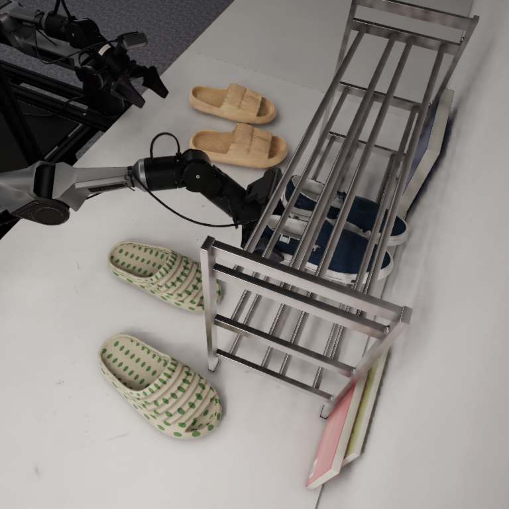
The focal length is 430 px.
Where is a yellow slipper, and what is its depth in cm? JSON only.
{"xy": [244, 139], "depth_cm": 107.2}
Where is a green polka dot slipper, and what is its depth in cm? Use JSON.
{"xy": [182, 403], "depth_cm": 71.7}
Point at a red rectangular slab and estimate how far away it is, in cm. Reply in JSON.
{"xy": [339, 416], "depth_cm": 64.2}
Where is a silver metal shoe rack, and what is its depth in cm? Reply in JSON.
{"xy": [334, 291], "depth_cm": 44.7}
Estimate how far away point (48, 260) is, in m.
0.924
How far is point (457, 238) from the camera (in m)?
0.481
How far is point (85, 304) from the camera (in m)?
0.870
